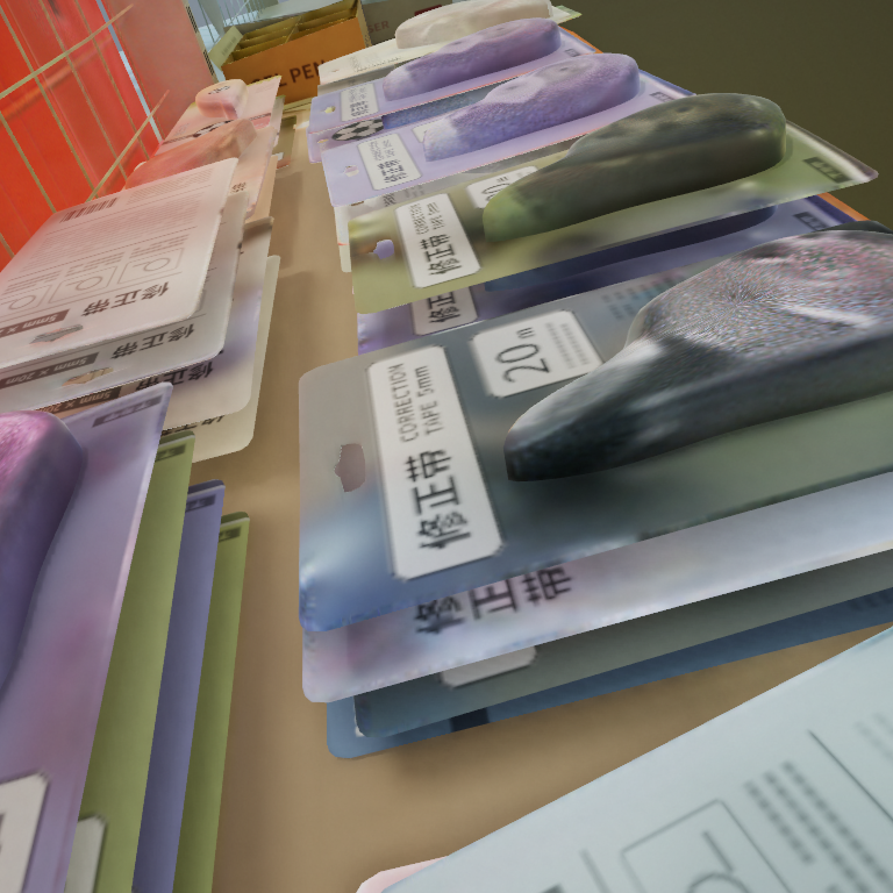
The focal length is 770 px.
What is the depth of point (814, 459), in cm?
13.1
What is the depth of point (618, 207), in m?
0.227
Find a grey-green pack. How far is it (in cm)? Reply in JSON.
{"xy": [819, 370], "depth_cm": 13.6}
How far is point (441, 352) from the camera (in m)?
0.189
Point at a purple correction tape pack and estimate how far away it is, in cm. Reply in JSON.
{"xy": [559, 108], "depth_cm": 31.2}
